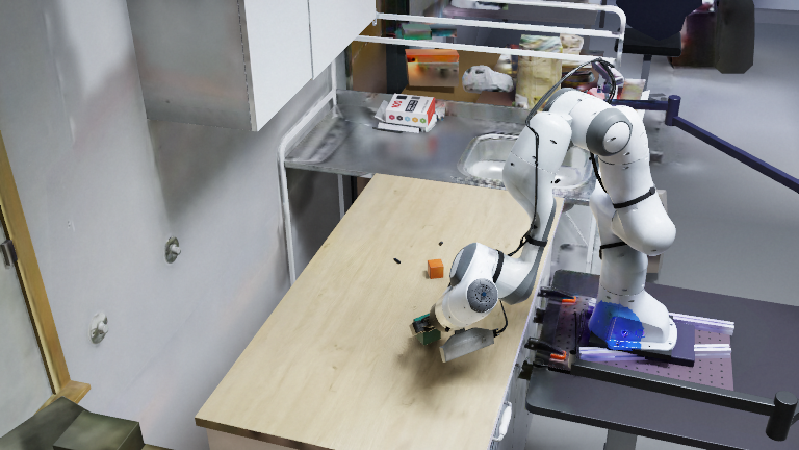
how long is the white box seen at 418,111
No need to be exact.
roughly 22cm

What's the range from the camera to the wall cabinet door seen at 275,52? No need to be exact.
roughly 210cm

